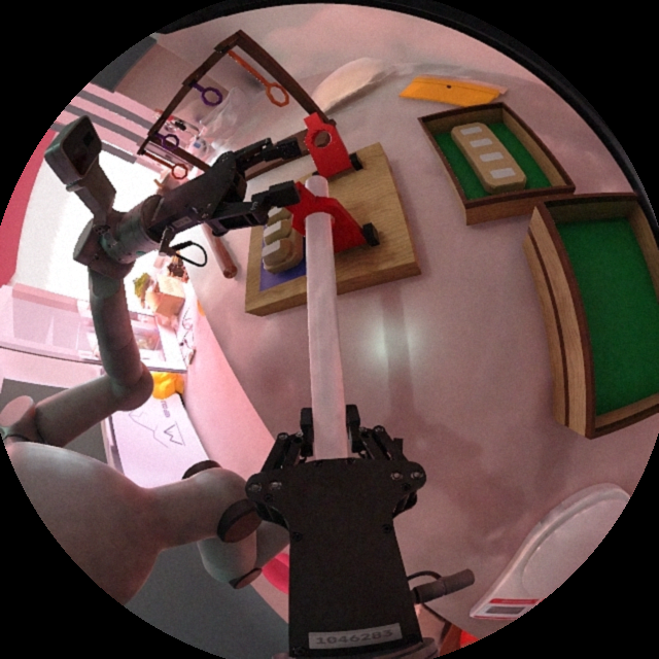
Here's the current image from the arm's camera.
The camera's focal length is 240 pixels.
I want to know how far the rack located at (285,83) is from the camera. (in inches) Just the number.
9.8
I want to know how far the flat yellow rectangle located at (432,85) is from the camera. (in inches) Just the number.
9.7
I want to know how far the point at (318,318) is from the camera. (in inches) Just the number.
6.4
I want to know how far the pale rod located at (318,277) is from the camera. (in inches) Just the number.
6.7
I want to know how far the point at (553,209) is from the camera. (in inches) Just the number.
4.3
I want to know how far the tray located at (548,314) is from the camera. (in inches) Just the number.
5.7
